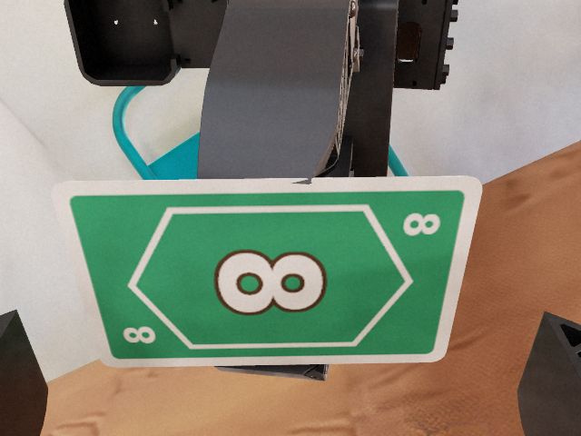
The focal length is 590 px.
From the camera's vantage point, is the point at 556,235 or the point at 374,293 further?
the point at 556,235

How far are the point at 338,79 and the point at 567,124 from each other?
3.352 feet

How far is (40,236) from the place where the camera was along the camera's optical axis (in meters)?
0.94

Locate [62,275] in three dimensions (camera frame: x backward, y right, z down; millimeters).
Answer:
(-946, -368, 93)

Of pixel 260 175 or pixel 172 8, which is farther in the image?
pixel 172 8

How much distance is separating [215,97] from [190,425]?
392 millimetres

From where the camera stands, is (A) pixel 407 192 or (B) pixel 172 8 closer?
(A) pixel 407 192

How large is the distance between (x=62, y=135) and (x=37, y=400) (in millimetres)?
996

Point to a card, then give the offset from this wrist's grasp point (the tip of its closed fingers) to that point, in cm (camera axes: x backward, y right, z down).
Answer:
(371, 279), offset (0.6, 1.9, 0.1)

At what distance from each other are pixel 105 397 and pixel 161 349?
451 millimetres

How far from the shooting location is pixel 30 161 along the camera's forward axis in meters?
0.99

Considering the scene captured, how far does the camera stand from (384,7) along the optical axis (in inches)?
7.56

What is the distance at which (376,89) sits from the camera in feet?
0.68

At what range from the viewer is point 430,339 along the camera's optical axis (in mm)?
139

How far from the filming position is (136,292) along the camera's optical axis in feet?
0.42

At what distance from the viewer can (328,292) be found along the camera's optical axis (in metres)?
0.13

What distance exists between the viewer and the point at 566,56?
941 mm

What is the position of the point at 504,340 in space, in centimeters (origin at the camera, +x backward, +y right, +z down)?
(-35.7, 13.0, 7.4)
